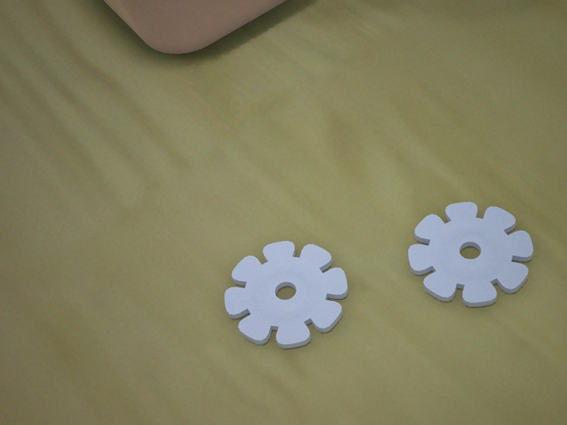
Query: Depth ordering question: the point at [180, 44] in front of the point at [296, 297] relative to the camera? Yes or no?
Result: No.
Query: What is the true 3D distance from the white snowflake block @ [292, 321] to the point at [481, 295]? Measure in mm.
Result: About 48 millimetres.
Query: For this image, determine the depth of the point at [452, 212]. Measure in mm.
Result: About 277 millimetres.
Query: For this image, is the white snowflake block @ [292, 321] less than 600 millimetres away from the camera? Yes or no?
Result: Yes.
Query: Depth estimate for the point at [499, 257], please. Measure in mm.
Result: About 267 millimetres.
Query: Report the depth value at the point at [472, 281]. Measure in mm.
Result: About 263 millimetres.
